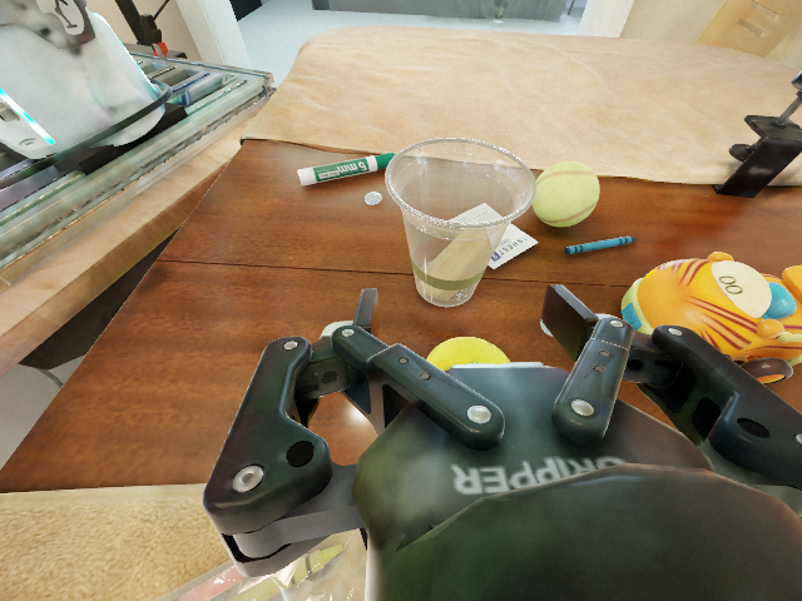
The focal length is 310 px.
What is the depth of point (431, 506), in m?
0.061
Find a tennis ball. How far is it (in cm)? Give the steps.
Position in the image: (567, 189)
Edge pixels: (565, 161), (565, 226)
Size in the image = 226 - 161 = 65 px
Actual size ≈ 6.1 cm
Distance = focal length × actual size / size in the image = 310 × 6.1 / 65 = 29.1 cm
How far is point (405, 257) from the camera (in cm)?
30.6
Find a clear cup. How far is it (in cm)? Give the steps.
Position in the image: (485, 190)
Edge pixels: (411, 258), (486, 142)
Size in the image = √((486 - 411)² + (258 - 142)²) = 138 px
Actual size ≈ 9.9 cm
Distance = focal length × actual size / size in the image = 310 × 9.9 / 138 = 22.2 cm
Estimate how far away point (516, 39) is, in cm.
70.8
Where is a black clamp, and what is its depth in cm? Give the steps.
Position in the image: (785, 150)
Edge pixels: (763, 115), (800, 153)
Size in the image = √((800 - 763)² + (153 - 115)²) = 53 px
Actual size ≈ 6.0 cm
Distance = focal length × actual size / size in the image = 310 × 6.0 / 53 = 35.1 cm
